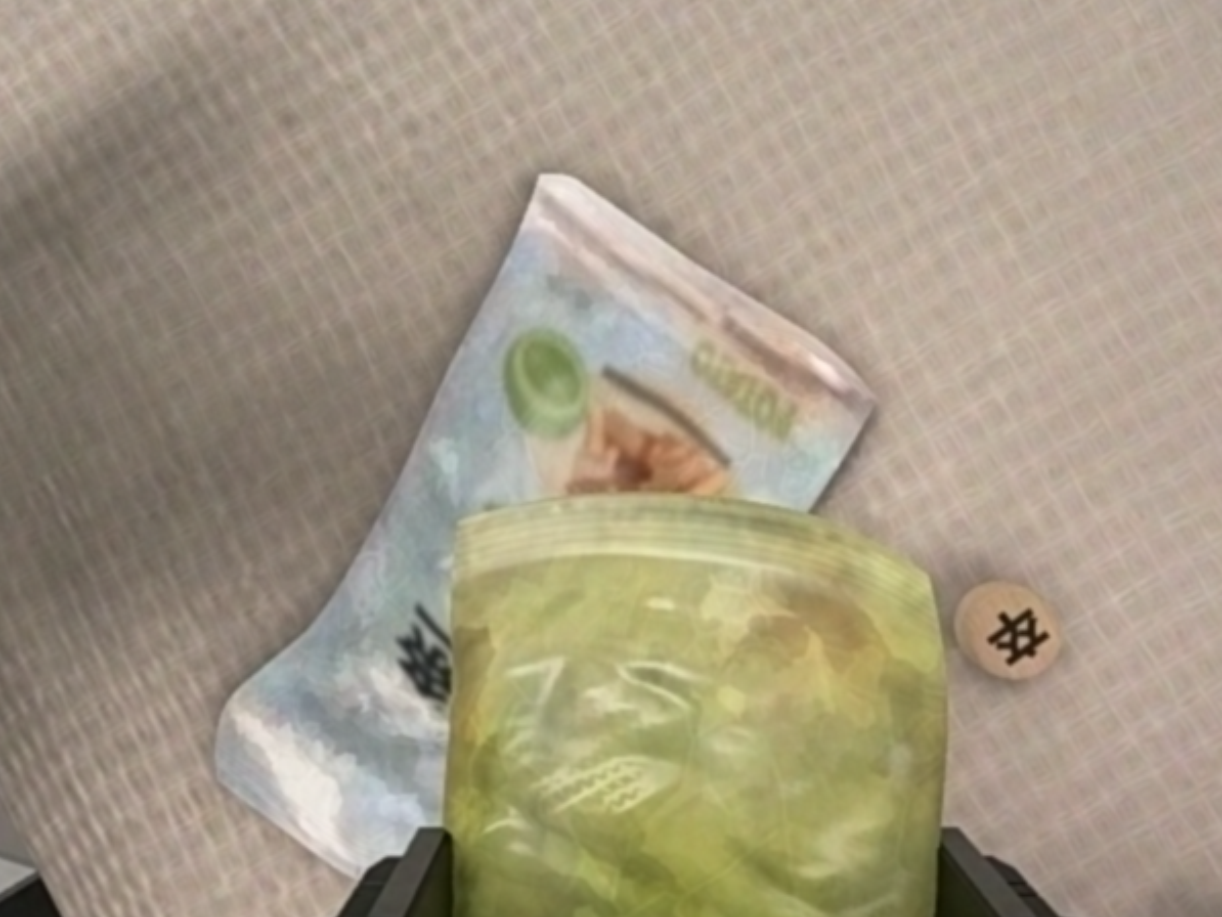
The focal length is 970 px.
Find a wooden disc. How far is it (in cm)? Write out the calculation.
Position in the image: (1014, 651)
Endpoints: (978, 664), (1043, 599)
Span in the image = √((1043 - 978)² + (664 - 599)²) = 92 px
True span ≈ 2.4 cm
Distance = focal length · true span / span in the image = 970 · 2.4 / 92 = 25.3 cm
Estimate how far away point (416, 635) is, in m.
0.267
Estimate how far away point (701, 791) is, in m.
0.157
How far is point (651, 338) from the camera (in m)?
0.275
